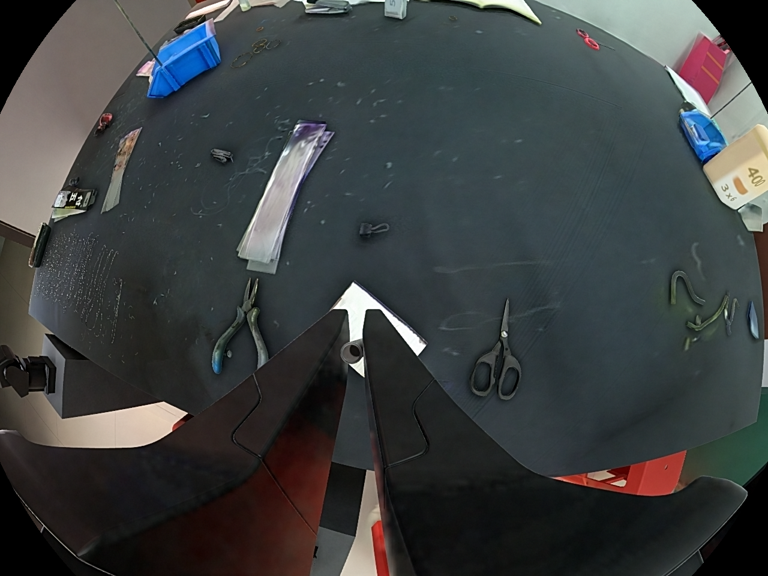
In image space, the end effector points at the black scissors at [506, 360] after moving down.
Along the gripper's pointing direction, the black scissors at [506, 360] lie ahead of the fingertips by 16.7 centimeters.
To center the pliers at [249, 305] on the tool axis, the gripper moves 15.0 centimeters to the left and 11.8 centimeters down.
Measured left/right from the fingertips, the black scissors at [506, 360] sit 14.9 centimeters to the right.
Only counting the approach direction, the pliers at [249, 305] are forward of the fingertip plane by 20.6 centimeters.
